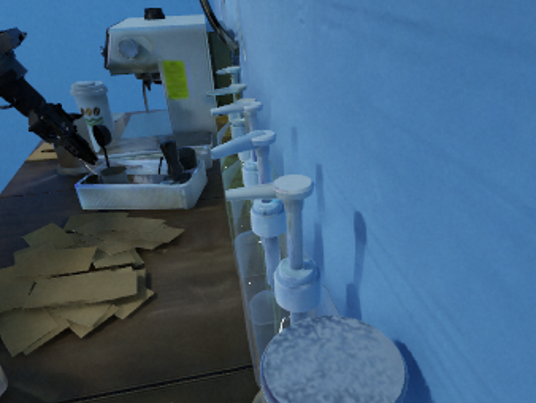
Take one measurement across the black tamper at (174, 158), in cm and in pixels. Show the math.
Actual size ≈ 8.9 cm
Edge pixels: (172, 139), (178, 184)
Size in the image = sqrt((178 - 172)^2 + (184 - 139)^2) = 45 px
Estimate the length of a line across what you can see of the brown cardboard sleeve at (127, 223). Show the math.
Actual size ≈ 11.8 cm
Edge pixels: (101, 222), (160, 226)
Size in the image = sqrt((160 - 101)^2 + (226 - 222)^2) = 59 px
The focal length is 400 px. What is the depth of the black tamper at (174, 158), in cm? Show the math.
Distance = focal length * actual size / size in the image = 400 * 8.9 / 45 = 79.1 cm
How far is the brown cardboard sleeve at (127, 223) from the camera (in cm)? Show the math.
Distance = focal length * actual size / size in the image = 400 * 11.8 / 59 = 80.0 cm
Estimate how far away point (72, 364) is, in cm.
50.9
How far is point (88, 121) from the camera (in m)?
1.085
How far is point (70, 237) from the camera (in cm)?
75.8
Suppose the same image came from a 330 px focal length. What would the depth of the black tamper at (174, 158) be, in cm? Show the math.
Distance = focal length * actual size / size in the image = 330 * 8.9 / 45 = 65.3 cm
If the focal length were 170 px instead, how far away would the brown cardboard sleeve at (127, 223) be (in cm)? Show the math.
Distance = focal length * actual size / size in the image = 170 * 11.8 / 59 = 34.0 cm
